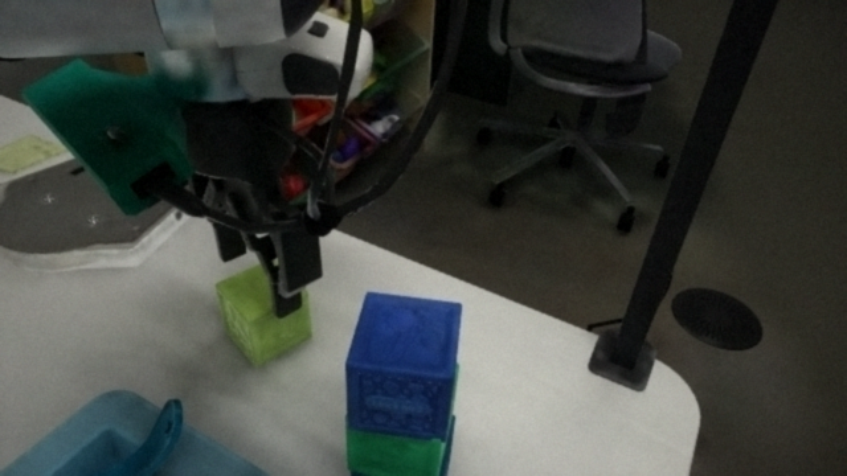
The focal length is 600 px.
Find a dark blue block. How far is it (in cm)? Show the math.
Pixel: (413, 345)
Opposite edges: (391, 435), (410, 296)
Apparent size = sqrt((410 - 391)^2 + (435 - 296)^2) = 140 px
Real size: about 7.4 cm
Depth = focal length * real size / apparent size = 600 * 7.4 / 140 = 31.7 cm
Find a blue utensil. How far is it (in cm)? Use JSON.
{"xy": [152, 454], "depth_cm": 30.5}
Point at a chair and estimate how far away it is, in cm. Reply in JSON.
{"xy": [618, 57], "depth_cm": 164.3}
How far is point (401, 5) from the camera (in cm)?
172.0
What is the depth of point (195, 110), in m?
0.342
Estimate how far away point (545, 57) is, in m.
1.706
